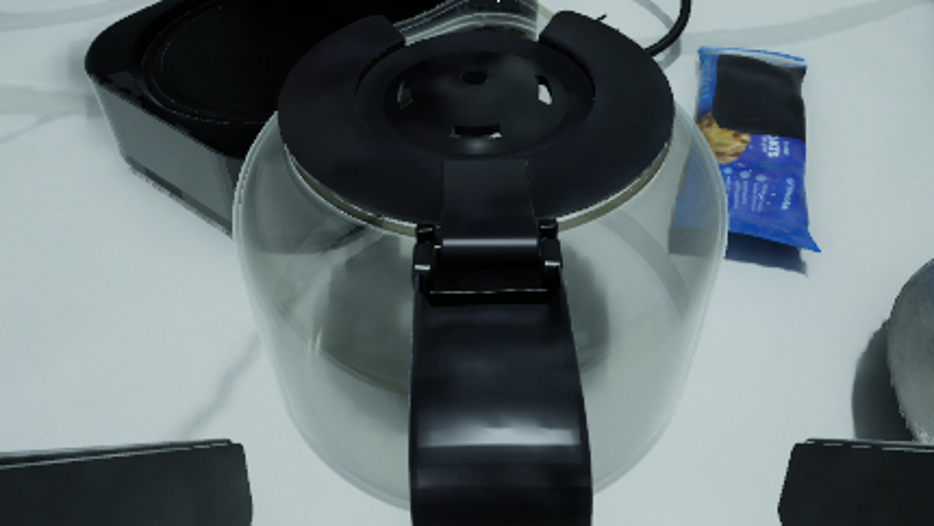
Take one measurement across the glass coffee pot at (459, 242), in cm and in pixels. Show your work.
Physical size: about 13.0 cm
Edges: (388, 504), (551, 13)
Size in pixels = sqrt((551 - 388)^2 + (504 - 13)^2) = 517 px
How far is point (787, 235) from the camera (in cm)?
26.0
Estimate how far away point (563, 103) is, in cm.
17.8
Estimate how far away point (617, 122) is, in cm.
16.8
